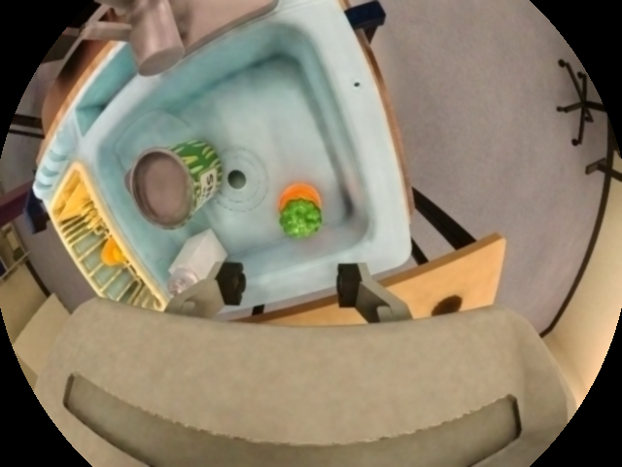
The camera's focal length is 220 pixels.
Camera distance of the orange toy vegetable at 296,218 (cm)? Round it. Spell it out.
Sixteen centimetres.
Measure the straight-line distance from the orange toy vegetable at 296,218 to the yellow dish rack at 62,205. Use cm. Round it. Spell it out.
Thirty-one centimetres.
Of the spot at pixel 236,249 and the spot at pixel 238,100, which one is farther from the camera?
The spot at pixel 236,249.
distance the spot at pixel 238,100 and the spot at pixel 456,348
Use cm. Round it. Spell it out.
Twenty-one centimetres.
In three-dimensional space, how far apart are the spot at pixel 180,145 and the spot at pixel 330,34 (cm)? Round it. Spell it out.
Thirteen centimetres.
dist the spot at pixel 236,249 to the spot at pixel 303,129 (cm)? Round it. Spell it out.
Fourteen centimetres.
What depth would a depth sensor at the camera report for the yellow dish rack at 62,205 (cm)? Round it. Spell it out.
Fifteen centimetres.
